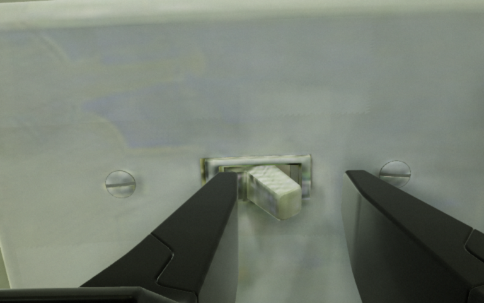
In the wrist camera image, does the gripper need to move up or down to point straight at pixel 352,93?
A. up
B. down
A
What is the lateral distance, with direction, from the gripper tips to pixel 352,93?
Right by 13 mm.
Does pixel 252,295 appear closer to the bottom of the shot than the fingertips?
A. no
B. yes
B
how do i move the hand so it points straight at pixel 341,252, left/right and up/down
Right by 14 mm / down by 19 mm.
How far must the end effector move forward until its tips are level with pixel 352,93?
7 mm.
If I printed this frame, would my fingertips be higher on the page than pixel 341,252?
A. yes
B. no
A
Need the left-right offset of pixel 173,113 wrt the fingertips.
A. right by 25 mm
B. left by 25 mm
B
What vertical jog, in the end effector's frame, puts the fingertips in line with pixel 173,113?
Up by 16 mm.
